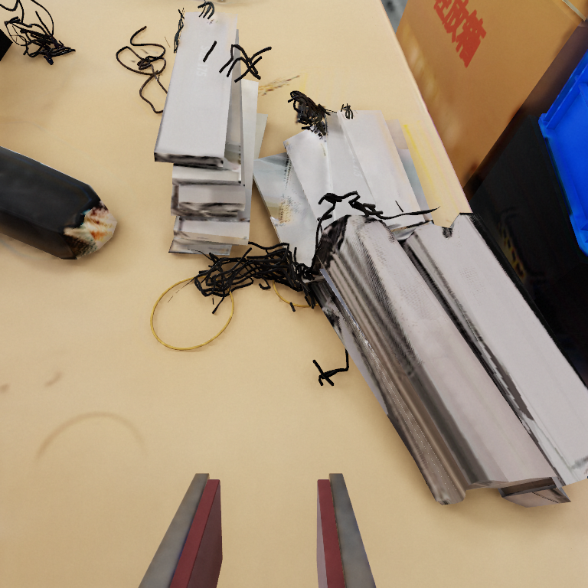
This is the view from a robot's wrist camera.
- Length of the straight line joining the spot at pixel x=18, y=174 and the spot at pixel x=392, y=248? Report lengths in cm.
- 21.6 cm.
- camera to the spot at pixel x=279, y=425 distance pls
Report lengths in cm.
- 19.7 cm.
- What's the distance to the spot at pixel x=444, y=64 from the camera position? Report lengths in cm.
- 82.4 cm.
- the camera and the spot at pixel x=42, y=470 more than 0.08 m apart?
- Yes.
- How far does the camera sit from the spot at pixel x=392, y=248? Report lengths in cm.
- 19.2 cm.
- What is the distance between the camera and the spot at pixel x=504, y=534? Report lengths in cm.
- 18.4 cm.
